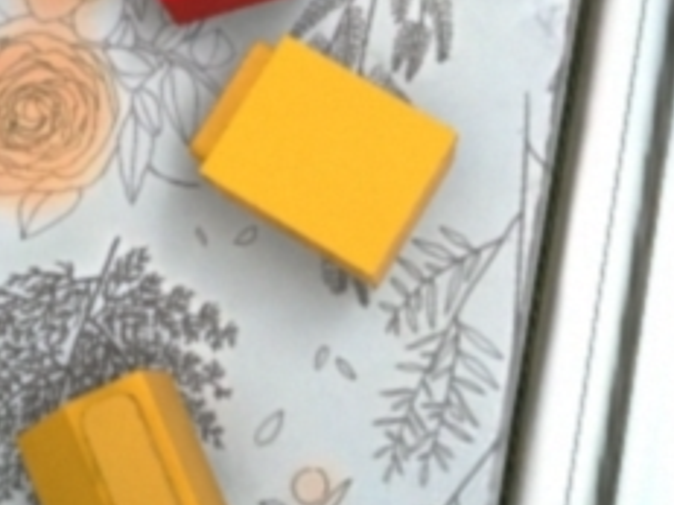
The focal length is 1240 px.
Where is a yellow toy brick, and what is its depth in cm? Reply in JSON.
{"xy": [389, 156], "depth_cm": 23.3}
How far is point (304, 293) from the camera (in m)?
0.26
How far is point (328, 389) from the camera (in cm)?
25.7
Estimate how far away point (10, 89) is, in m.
0.28
